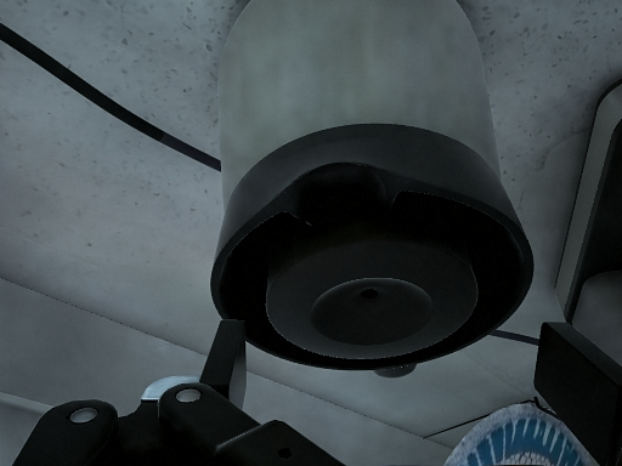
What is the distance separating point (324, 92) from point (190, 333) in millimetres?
425

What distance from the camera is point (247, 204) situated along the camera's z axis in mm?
195

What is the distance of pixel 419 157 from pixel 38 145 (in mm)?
307

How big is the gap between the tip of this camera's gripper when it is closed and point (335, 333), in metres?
0.069

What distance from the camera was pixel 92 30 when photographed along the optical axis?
0.313 meters

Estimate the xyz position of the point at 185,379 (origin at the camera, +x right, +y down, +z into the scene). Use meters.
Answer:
(-0.029, 0.033, 0.120)

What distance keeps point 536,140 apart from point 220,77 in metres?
0.232

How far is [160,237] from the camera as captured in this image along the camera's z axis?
1.492 feet

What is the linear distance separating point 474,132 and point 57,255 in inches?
15.56

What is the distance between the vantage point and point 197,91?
346 mm

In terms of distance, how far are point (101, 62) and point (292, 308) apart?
21.9 cm

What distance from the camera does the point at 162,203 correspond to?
423 millimetres

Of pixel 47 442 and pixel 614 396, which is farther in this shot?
pixel 614 396

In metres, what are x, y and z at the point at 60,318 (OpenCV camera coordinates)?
(-0.246, 0.084, 0.515)

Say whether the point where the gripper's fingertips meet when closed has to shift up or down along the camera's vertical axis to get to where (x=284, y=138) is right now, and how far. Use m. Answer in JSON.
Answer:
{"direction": "up", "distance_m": 0.069}

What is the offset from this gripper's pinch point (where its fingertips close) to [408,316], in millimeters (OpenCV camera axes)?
(19, 4, 61)

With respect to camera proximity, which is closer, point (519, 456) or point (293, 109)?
point (293, 109)

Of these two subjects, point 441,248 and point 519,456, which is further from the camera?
point 519,456

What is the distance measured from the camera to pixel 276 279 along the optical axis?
202 mm

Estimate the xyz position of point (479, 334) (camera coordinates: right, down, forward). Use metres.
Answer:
(0.079, 0.048, 0.246)

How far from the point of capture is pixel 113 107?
10.68 inches

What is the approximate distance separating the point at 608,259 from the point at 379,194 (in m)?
0.311

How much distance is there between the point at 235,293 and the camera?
239mm

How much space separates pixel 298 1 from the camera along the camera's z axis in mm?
249

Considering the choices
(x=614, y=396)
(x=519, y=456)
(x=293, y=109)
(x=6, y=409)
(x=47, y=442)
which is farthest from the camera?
(x=519, y=456)

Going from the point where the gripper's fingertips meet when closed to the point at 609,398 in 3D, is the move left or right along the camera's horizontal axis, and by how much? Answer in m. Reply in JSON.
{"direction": "right", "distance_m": 0.044}

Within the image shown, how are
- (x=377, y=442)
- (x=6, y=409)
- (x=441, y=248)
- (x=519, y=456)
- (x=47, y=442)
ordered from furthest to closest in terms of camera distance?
(x=377, y=442) > (x=519, y=456) > (x=6, y=409) > (x=441, y=248) > (x=47, y=442)
